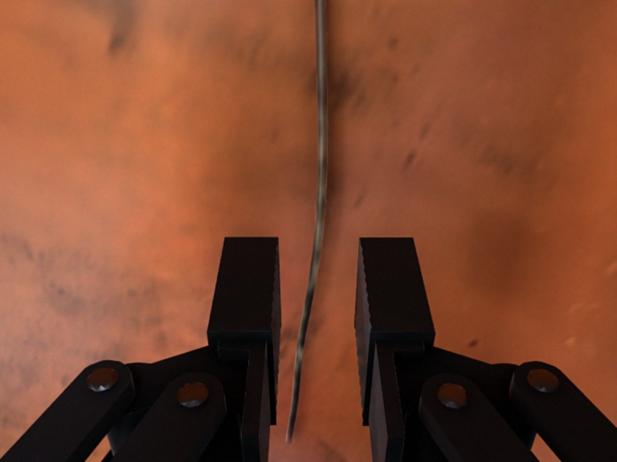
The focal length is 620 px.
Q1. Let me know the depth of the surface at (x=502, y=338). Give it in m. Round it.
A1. 0.15m.

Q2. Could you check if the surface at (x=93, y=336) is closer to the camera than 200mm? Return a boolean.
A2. True

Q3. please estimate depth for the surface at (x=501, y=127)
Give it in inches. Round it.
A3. 5in.

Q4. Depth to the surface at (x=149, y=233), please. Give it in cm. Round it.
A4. 13cm.

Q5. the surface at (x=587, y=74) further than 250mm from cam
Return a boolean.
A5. False

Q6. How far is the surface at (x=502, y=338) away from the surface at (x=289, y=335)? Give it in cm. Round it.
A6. 5cm.

